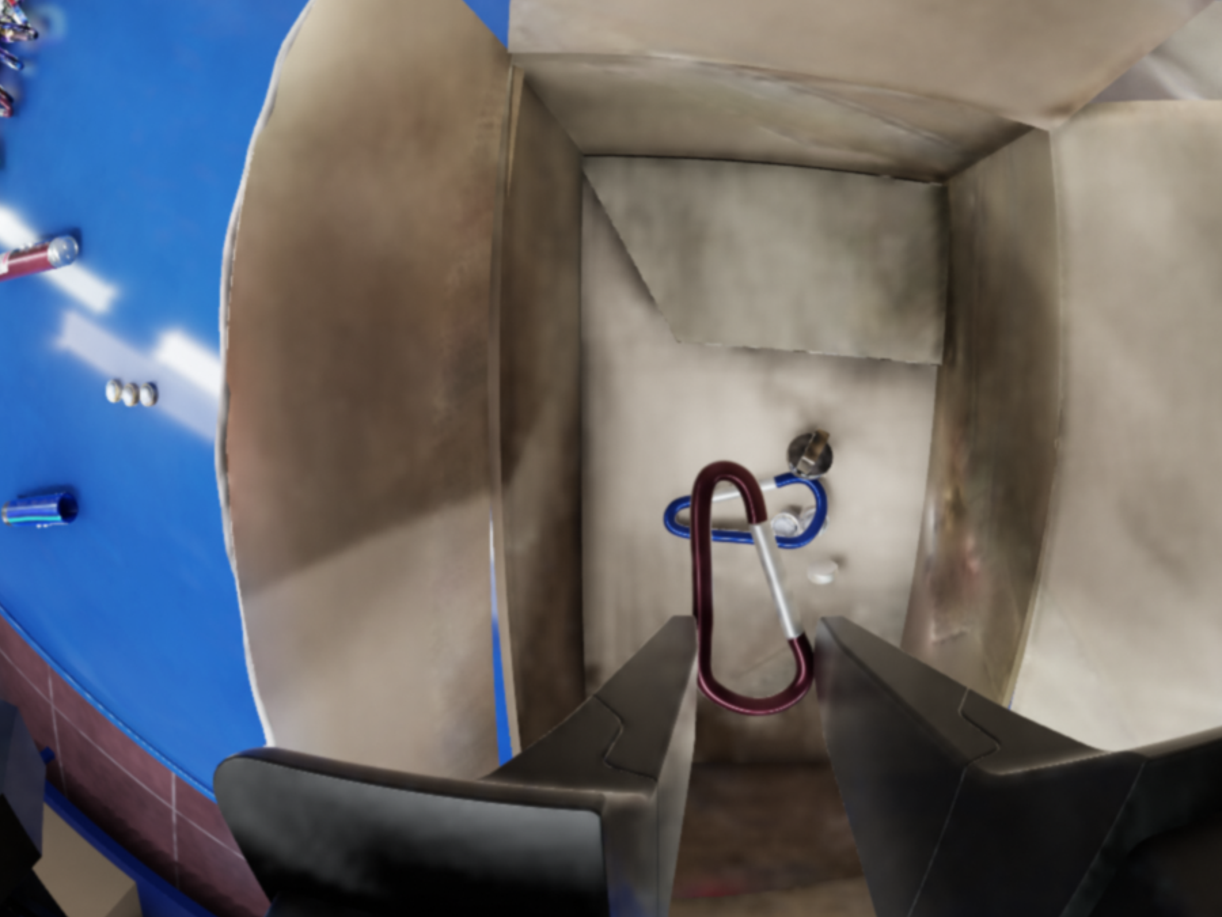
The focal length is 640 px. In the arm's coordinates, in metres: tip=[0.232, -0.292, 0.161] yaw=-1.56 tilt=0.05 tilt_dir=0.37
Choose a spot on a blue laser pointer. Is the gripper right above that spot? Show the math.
Blue laser pointer: pixel (29, 515)
Going straight down, the gripper lands at: (725, 516)
Error right in the picture ≈ -0.299 m
Error up in the picture ≈ -0.013 m
Picture right, in the arm's axes = (cos(yaw), sin(yaw)) = (cos(-1.56), sin(-1.56)) = (0.011, -1.000)
Picture up, in the arm's axes = (-sin(yaw), cos(yaw)) = (1.000, 0.011)
Move = error right * picture right + error up * picture up = -0.299 * (0.011, -1.000) + (-0.013) * (1.000, 0.011) = (-0.016, 0.299) m
Target = tip + move = (0.232, -0.292) + (-0.016, 0.299) = (0.216, 0.007) m
Distance to move = sqrt((-0.016)^2 + 0.299^2) = 0.299 m
Lined up (within 0.02 m)? 0.299 >= 0.02, so no
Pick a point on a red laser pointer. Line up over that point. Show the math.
Red laser pointer: pixel (19, 261)
Going straight down, the gripper lands at: (725, 516)
Error right in the picture ≈ -0.287 m
Error up in the picture ≈ 0.095 m
Picture right, in the arm's axes = (cos(yaw), sin(yaw)) = (cos(-1.56), sin(-1.56)) = (0.011, -1.000)
Picture up, in the arm's axes = (-sin(yaw), cos(yaw)) = (1.000, 0.011)
Move = error right * picture right + error up * picture up = -0.287 * (0.011, -1.000) + 0.095 * (1.000, 0.011) = (0.092, 0.288) m
Target = tip + move = (0.232, -0.292) + (0.092, 0.288) = (0.324, -0.004) m
Distance to move = sqrt(0.092^2 + 0.288^2) = 0.302 m
Lined up already (within 0.02 m)? 0.302 >= 0.02, so no
